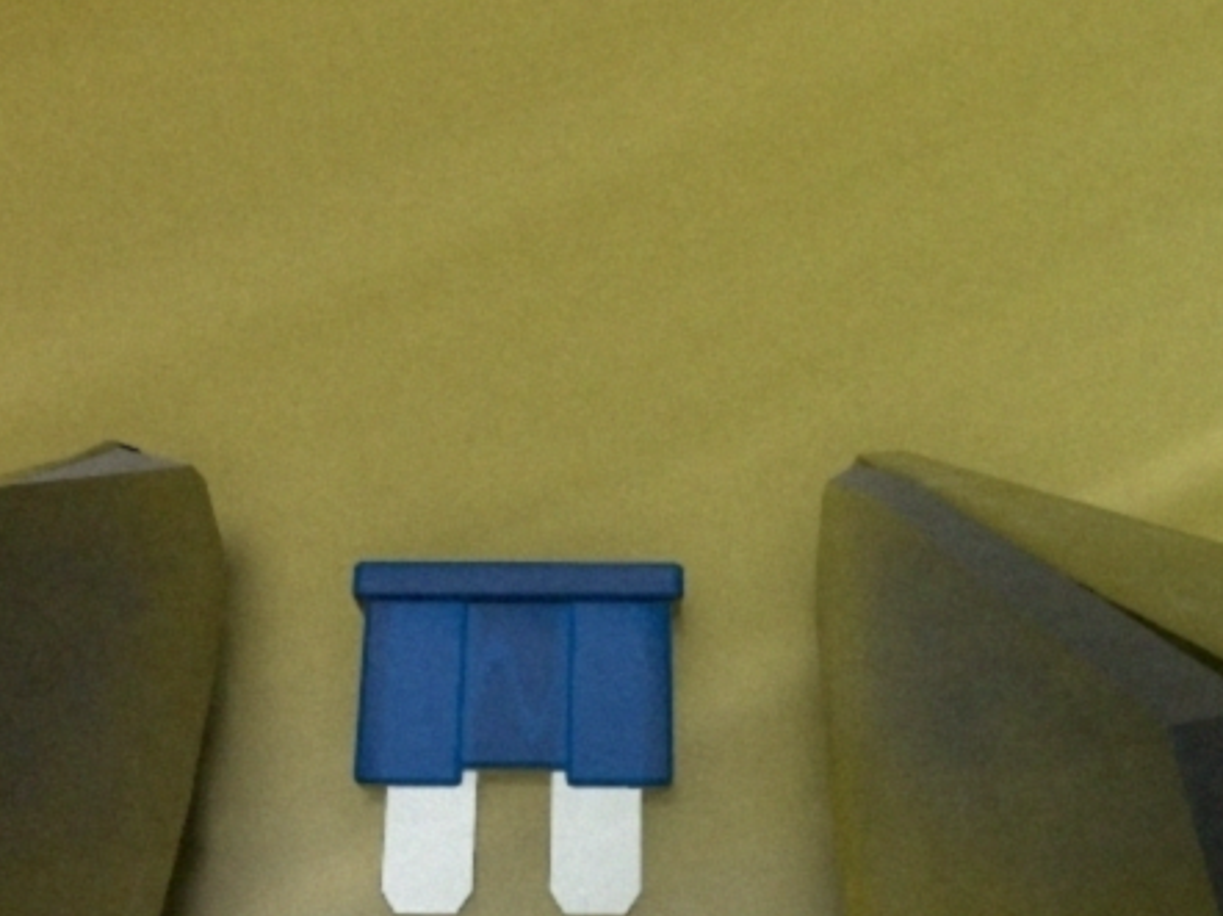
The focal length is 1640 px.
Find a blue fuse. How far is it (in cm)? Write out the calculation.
Pixel: (485, 640)
Opposite edges: (356, 740), (671, 740)
Size in pixels = 671 - 356 = 315 px
Real size ≈ 1.8 cm
Depth = focal length * real size / size in pixels = 1640 * 1.8 / 315 = 9.4 cm
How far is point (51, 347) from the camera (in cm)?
11.0
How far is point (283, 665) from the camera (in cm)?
9.8
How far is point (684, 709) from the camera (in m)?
0.097
